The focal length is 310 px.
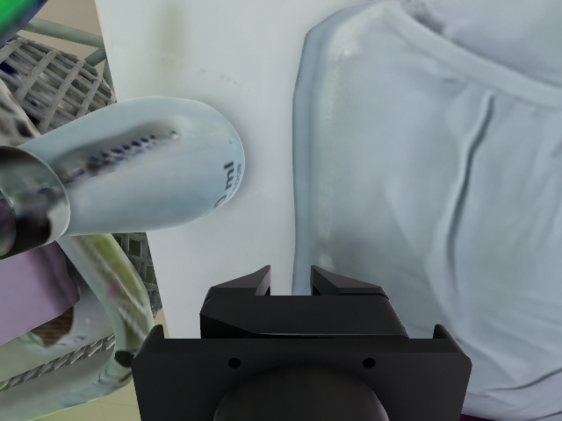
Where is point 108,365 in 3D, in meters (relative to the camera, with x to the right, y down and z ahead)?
(-0.227, 0.204, 0.414)

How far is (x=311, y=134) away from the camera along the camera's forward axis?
199 millimetres

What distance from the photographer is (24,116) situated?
0.389 metres

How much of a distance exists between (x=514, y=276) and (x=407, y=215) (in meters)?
0.063

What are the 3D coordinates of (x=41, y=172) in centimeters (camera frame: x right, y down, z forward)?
(-7.8, -1.2, 10.2)

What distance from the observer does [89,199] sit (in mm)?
117

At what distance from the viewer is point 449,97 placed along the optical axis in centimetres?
15.2

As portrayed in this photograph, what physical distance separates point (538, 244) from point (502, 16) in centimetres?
11.0

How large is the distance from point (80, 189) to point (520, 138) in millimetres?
190

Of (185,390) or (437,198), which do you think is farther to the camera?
(437,198)

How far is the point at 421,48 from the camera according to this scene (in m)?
0.152

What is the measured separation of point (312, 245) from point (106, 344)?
0.498 meters

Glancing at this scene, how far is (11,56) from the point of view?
448 millimetres

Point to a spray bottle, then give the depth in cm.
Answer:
(106, 147), 12.6 cm

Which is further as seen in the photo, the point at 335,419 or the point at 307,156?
the point at 307,156

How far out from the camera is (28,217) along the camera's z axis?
0.315ft

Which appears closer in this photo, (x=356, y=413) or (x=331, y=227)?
(x=356, y=413)

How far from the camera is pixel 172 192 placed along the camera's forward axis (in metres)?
0.153
